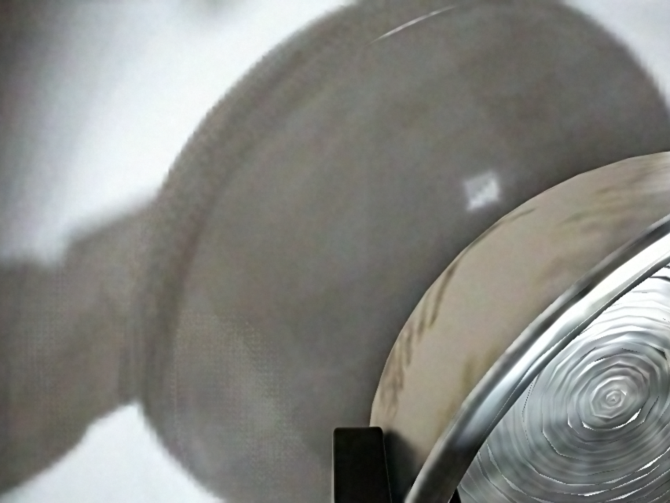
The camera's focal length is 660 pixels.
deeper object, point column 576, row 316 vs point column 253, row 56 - Point column 253, row 56.
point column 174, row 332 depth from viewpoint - 0.118 metres.
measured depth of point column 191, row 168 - 0.107 metres.
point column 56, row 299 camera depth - 0.097 metres.
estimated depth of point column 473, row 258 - 0.095 metres.
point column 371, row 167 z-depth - 0.117 metres.
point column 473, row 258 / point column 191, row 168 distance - 0.047 metres.
